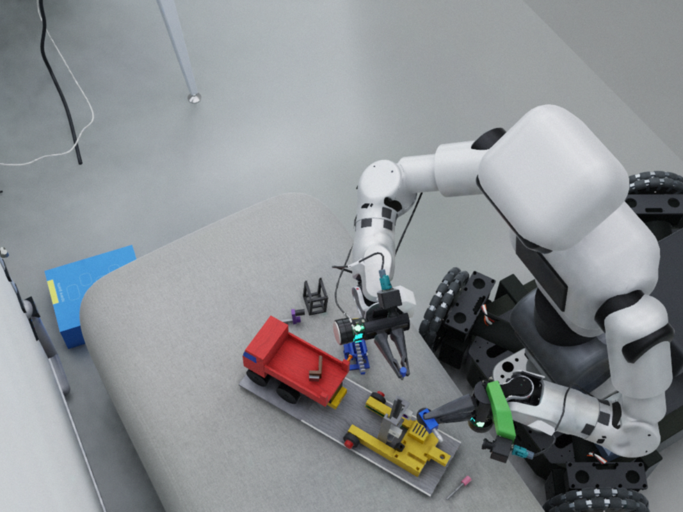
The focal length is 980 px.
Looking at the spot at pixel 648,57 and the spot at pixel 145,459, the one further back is the spot at pixel 648,57.
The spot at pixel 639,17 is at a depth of 2.85 metres.
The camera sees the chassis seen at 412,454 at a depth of 1.69 metres.
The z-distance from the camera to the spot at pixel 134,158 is 2.55 metres.
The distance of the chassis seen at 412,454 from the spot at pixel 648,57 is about 1.57 metres.
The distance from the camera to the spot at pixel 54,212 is 2.46 metres.
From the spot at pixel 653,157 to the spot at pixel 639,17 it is 0.51 metres.
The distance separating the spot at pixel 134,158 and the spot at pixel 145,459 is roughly 0.99 metres.
